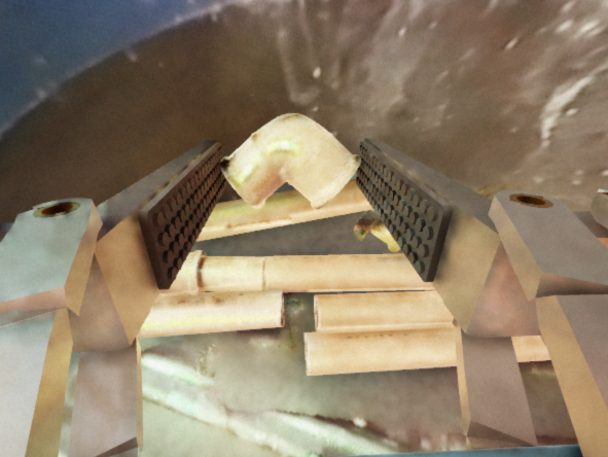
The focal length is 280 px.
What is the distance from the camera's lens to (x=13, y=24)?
0.238ft

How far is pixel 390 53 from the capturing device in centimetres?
10.7

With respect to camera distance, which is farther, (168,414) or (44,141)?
(168,414)

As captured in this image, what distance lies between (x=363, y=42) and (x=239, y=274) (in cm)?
11.4

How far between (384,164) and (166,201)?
6.8 cm

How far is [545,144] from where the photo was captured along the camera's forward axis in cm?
12.9

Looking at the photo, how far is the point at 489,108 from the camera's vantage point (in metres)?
0.124

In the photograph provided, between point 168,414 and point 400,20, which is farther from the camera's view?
point 168,414

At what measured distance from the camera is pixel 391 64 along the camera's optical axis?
112 millimetres

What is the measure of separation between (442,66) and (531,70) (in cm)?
3.1

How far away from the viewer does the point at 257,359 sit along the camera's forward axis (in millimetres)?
150

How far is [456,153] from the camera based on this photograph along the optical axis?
0.150 metres

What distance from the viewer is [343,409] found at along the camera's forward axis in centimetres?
14.2

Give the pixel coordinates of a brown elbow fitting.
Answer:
(305,165)

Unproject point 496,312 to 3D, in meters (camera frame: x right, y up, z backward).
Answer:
(0.035, -0.015, -0.053)

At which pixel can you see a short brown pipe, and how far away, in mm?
[262,315], 138 mm

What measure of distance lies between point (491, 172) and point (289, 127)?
11.6 centimetres

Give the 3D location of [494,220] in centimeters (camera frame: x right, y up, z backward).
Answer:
(3.3, 0.1, -4.9)

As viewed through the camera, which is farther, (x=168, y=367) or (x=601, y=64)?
(x=168, y=367)
